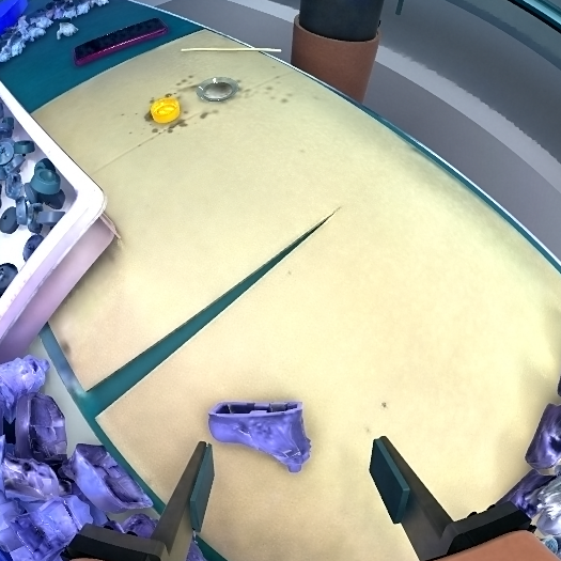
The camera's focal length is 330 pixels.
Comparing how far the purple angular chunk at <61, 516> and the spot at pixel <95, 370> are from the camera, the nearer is the purple angular chunk at <61, 516>.
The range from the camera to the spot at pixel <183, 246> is 25.9 cm.
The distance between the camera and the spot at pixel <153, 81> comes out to 35.1 cm.
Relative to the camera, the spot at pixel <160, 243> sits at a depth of 25.9 cm.
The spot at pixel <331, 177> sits 29.6 cm from the camera.
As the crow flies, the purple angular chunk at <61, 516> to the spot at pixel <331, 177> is 34.7 cm.
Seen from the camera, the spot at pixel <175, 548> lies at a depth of 7.9 cm.
